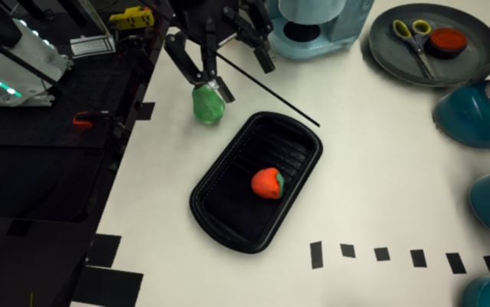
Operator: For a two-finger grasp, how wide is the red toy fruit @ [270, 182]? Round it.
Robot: Approximately 5 cm
